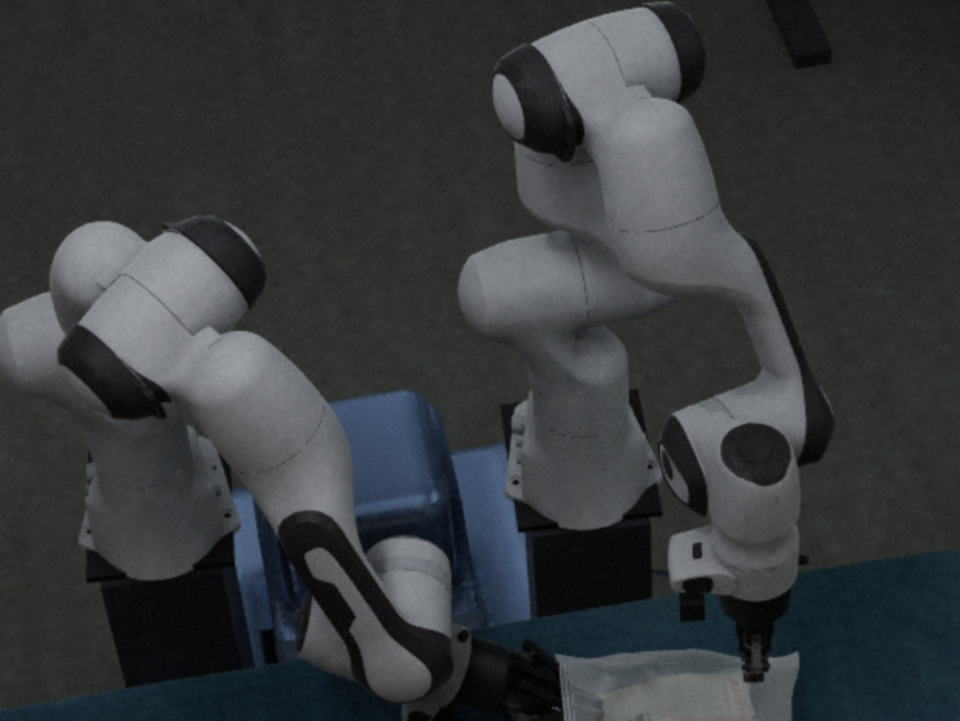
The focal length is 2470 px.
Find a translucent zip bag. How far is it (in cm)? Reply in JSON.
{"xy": [643, 697], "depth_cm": 260.7}
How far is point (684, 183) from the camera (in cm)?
234.9
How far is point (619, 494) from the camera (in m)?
2.87
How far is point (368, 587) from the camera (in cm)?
237.7
